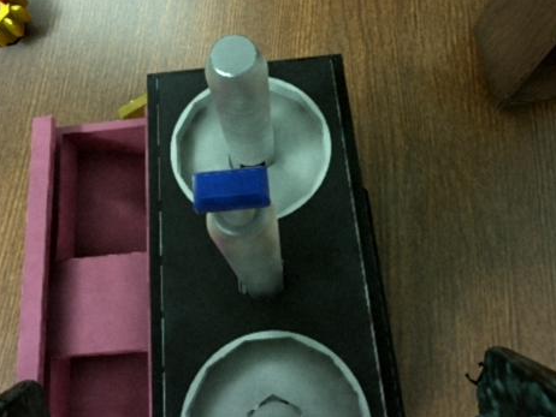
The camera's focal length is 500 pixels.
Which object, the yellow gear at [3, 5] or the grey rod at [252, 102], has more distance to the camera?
yellow gear
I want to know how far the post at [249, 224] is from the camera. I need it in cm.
6.5
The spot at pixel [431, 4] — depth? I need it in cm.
28.6
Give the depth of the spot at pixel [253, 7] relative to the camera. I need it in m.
0.289
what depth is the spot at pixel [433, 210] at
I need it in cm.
25.2
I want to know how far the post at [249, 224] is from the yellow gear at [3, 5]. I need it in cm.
28.0
